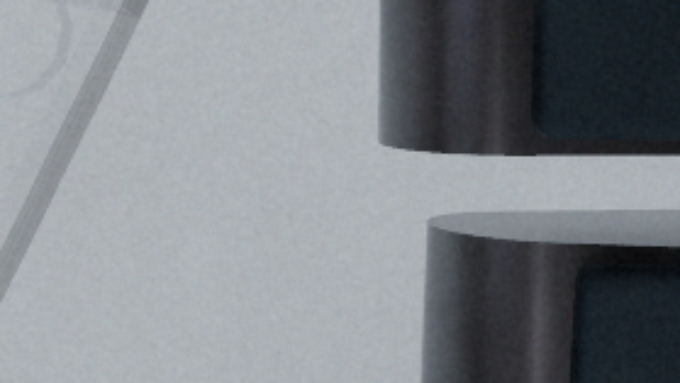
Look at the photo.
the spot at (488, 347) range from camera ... 105 mm
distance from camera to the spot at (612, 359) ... 102 mm
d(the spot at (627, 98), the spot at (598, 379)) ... 16 mm
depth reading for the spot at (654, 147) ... 103 mm
